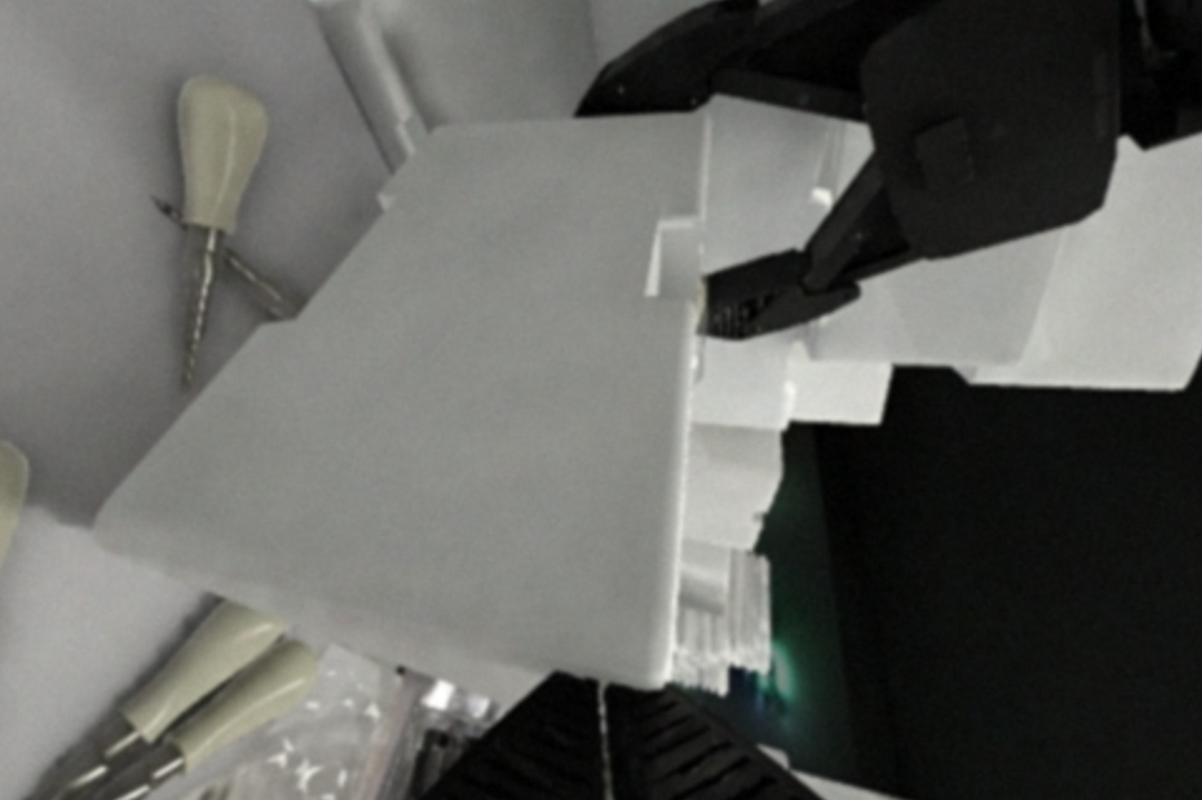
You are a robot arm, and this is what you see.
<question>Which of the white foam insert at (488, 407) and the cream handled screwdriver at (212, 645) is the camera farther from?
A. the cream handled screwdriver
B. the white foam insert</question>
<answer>A. the cream handled screwdriver</answer>
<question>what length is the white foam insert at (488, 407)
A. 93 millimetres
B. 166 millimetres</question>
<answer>B. 166 millimetres</answer>
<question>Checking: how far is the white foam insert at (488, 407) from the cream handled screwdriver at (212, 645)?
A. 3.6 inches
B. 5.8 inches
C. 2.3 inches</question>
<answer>B. 5.8 inches</answer>
